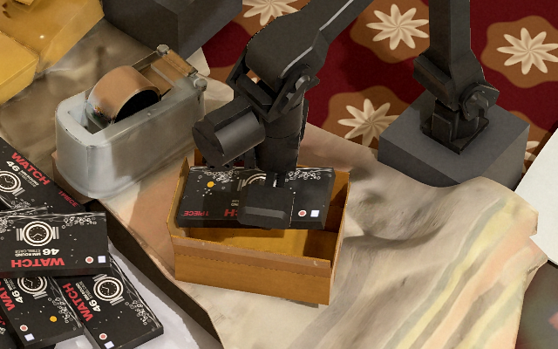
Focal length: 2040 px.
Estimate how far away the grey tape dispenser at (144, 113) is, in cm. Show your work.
Actual size ≈ 22.1 cm
Opposite edges: (56, 167), (204, 78)
Apparent size = √((204 - 56)² + (167 - 78)²) = 173 px
Distance = focal length · actual size / apparent size = 2040 · 22.1 / 173 = 260.6 cm
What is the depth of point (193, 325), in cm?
257.0
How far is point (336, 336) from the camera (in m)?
2.501
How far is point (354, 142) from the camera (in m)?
2.695
